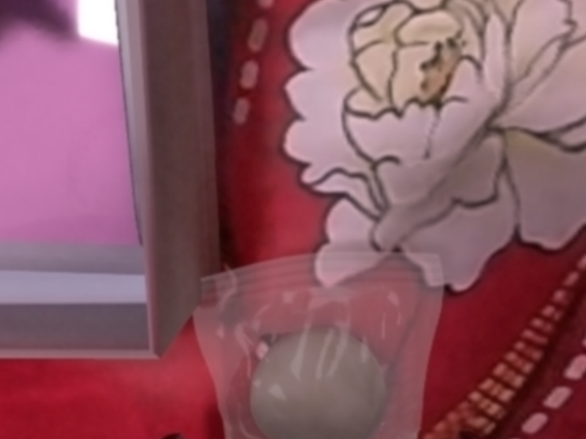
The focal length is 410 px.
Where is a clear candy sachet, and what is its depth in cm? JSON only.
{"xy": [293, 363], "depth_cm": 8.8}
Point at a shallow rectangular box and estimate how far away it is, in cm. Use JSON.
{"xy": [17, 322], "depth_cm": 8.3}
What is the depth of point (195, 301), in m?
0.091
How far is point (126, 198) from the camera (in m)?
0.097
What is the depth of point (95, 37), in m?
0.087
